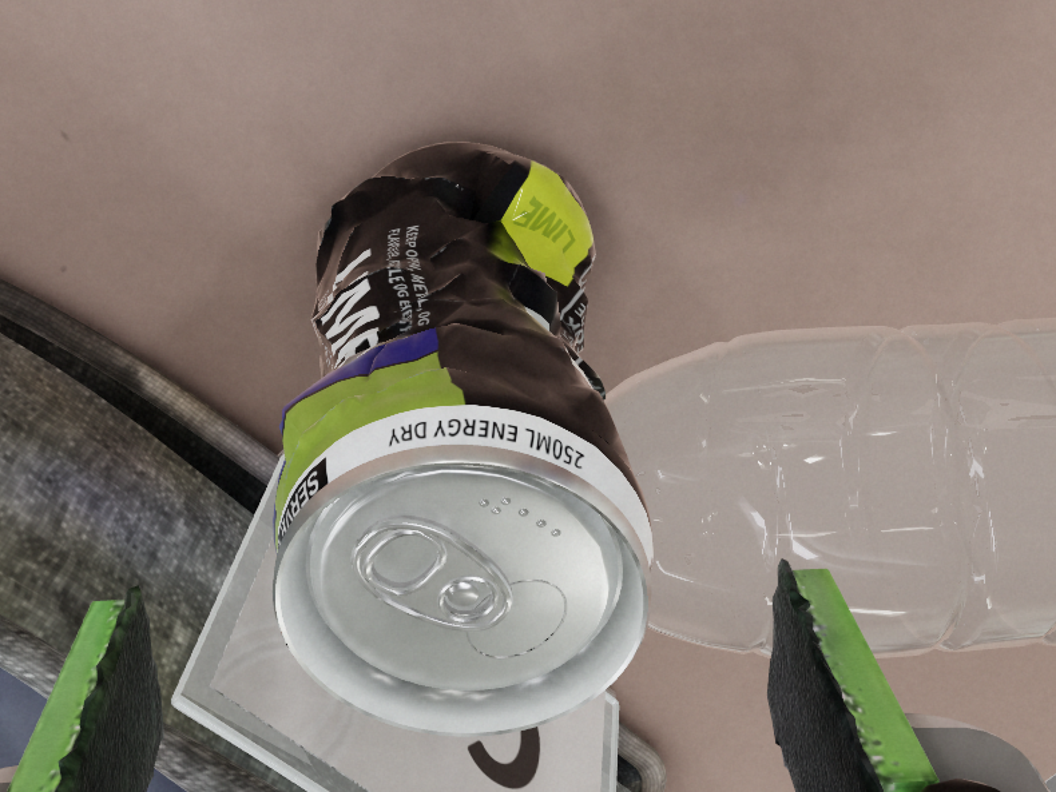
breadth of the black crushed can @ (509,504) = 2.0 inches
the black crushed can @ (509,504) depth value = 6.2 inches
